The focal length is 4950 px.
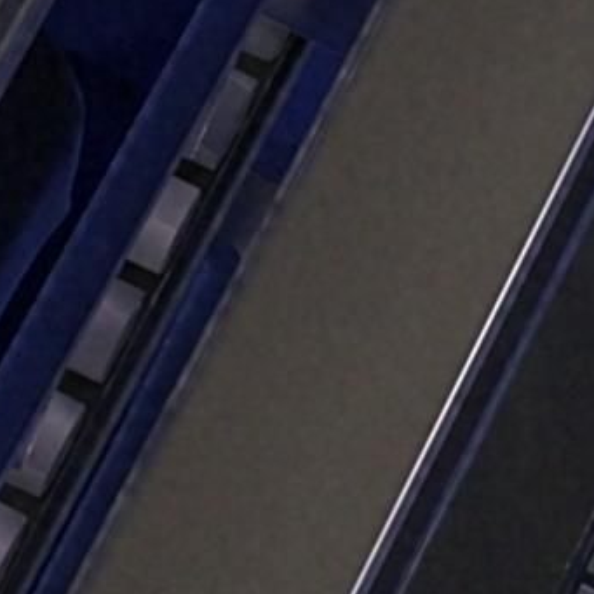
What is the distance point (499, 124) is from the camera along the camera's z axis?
2.596ft

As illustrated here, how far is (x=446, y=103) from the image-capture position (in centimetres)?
79.2

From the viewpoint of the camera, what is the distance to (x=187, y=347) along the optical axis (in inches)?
70.85

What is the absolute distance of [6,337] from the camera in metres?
1.384

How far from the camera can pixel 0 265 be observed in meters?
1.302

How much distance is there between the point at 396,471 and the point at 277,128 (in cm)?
125.3

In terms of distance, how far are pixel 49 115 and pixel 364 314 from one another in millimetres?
532

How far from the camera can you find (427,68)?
0.793m

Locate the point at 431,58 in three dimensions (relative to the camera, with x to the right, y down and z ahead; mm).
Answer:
(21, -38, 794)

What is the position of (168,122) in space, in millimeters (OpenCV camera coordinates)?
(-32, -43, 1228)

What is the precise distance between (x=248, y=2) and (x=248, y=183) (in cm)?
64.7

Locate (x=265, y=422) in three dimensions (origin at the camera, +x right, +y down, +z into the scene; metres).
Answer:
(-0.005, 0.020, 0.770)

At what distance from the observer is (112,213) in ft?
3.996

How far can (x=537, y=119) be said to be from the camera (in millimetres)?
792

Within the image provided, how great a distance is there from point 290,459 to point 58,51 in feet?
1.829

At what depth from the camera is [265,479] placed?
30.20 inches
